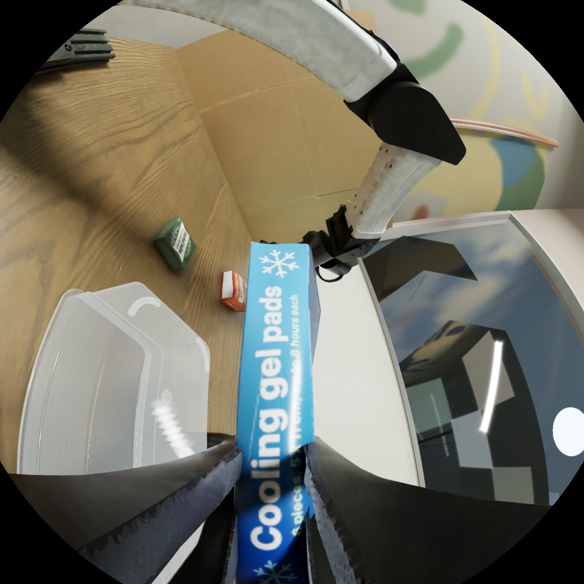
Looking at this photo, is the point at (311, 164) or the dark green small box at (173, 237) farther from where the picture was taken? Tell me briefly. The point at (311, 164).
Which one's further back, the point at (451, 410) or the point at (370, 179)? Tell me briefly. It's the point at (451, 410).
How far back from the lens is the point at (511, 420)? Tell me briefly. Depth: 36.5 centimetres.
